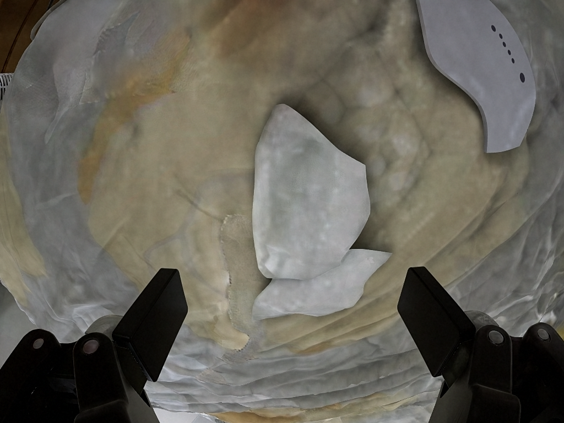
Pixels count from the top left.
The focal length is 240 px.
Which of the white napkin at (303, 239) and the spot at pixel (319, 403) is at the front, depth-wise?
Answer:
The white napkin at (303, 239) is closest.
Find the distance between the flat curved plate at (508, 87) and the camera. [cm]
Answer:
Maybe 12.2 cm.
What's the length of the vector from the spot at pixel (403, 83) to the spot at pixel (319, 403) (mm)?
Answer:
Estimated: 416 mm.
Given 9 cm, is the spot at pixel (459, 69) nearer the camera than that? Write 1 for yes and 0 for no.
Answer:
0
